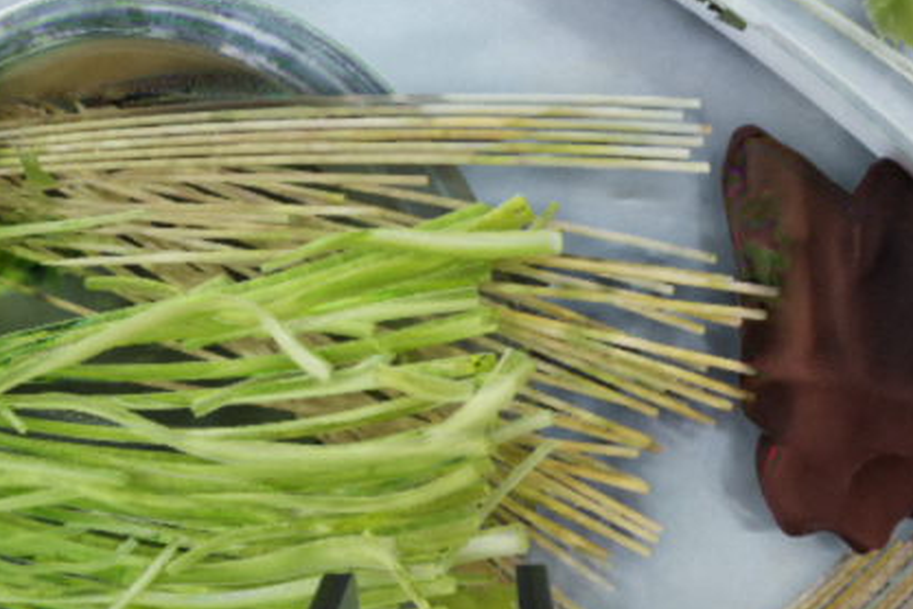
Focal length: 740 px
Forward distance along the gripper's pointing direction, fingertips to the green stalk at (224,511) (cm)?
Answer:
6.0 cm.
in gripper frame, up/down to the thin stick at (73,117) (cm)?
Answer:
Up 14.0 cm.
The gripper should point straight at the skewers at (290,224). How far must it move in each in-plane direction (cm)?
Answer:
Left 6.3 cm, then up 9.0 cm.
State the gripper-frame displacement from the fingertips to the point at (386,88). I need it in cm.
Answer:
Left 2.7 cm, then up 14.2 cm, then forward 12.9 cm.
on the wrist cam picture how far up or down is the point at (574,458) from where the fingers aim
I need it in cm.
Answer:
Up 0.7 cm.
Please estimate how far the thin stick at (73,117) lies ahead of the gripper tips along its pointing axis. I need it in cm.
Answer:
13.6 cm.
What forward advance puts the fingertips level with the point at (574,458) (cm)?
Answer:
9.8 cm.
